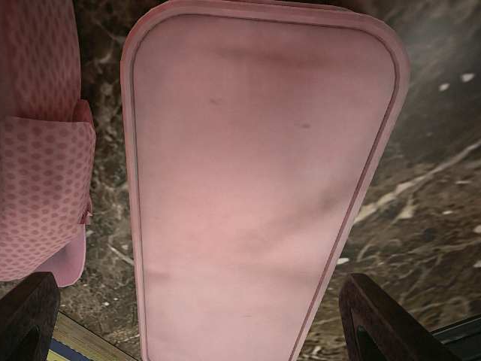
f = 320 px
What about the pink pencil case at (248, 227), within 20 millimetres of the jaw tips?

no

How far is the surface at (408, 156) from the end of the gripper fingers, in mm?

107

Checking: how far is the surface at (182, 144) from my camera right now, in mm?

110

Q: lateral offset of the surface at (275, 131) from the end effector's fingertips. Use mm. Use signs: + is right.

26

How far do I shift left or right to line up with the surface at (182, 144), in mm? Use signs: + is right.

-5

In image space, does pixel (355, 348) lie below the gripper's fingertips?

yes

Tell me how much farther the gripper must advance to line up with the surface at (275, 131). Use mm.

32

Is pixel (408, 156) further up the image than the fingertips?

yes

